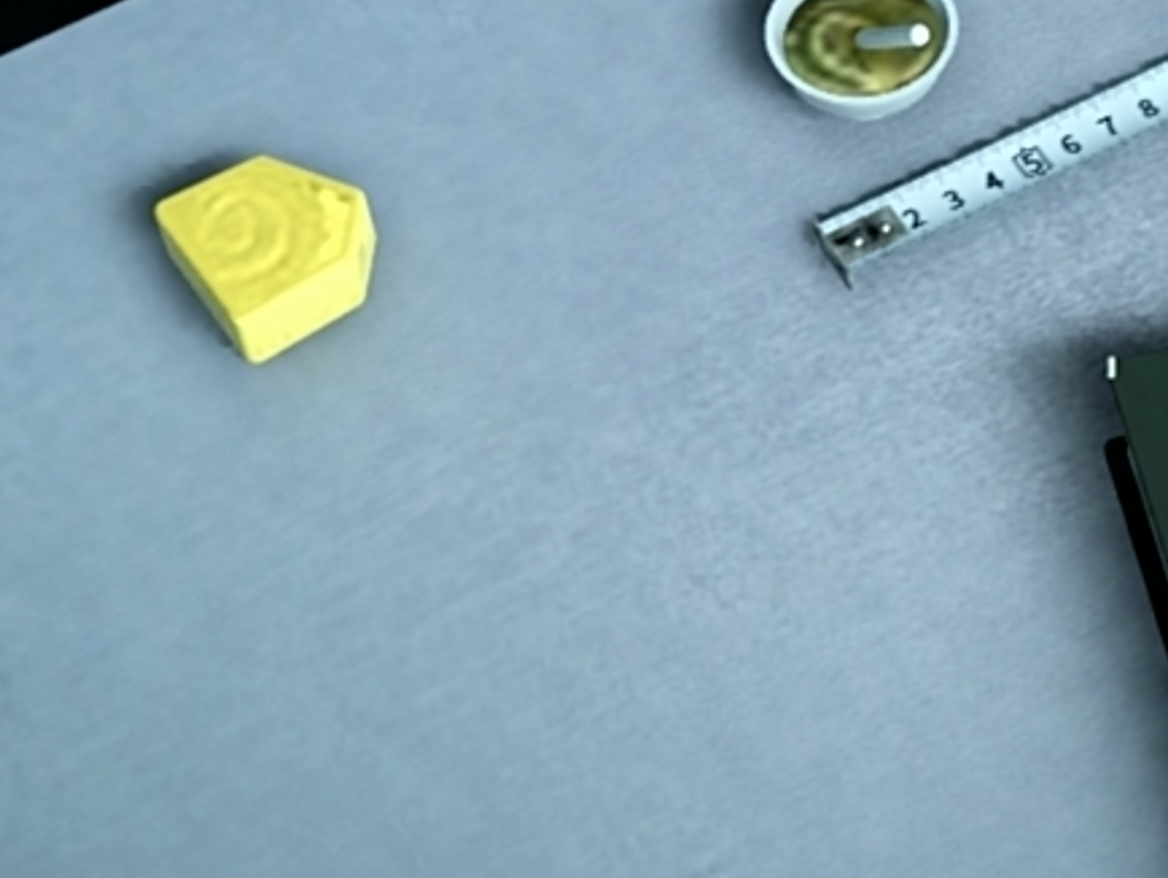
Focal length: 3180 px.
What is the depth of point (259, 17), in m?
0.773
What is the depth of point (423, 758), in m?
0.650
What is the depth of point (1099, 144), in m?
0.710
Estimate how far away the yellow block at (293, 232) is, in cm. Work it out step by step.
Real size ~ 4.4 cm
Edges: (195, 290), (363, 193)
Apparent size = sqrt((363 - 195)**2 + (290 - 193)**2) = 194 px
Depth = focal length * real size / apparent size = 3180 * 4.4 / 194 = 72.1 cm
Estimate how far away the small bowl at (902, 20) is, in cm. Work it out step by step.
Real size ~ 4.2 cm
Edges: (767, 37), (955, 37)
Apparent size = 955 - 767 = 188 px
Depth = focal length * real size / apparent size = 3180 * 4.2 / 188 = 71.0 cm
